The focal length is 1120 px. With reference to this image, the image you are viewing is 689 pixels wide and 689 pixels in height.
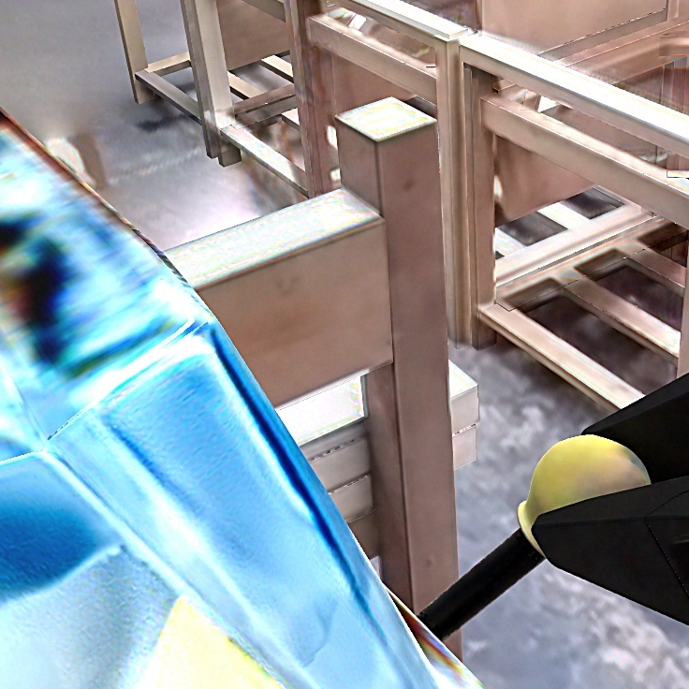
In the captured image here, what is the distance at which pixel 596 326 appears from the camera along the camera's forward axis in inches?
70.51

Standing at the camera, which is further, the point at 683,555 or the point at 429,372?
the point at 429,372

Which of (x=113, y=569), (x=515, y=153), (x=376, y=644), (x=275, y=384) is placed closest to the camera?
(x=113, y=569)

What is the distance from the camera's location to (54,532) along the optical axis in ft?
0.435

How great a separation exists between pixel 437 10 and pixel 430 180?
4.599 feet

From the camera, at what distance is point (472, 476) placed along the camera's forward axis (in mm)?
1541

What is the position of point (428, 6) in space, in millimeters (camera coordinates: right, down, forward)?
(152, -613, 2009)

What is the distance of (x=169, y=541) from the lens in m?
0.142

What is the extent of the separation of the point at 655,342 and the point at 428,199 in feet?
3.163

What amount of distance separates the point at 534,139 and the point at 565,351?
1.064 feet

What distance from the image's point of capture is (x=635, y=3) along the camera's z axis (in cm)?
163.2

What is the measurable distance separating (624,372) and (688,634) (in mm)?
478

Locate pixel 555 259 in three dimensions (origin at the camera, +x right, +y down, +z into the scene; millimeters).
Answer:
(334, -135, 1795)

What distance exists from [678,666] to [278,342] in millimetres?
777

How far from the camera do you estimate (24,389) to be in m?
0.147

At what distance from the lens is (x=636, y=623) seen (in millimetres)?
1327

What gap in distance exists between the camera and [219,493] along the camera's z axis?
147 millimetres

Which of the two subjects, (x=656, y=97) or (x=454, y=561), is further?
(x=656, y=97)

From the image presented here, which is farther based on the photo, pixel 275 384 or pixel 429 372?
pixel 429 372

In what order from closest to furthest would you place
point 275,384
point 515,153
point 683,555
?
point 683,555
point 275,384
point 515,153

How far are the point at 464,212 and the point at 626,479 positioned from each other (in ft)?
4.677

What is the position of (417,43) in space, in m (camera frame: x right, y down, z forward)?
(0.133, -0.551, 2.033)

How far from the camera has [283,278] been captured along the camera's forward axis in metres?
0.692
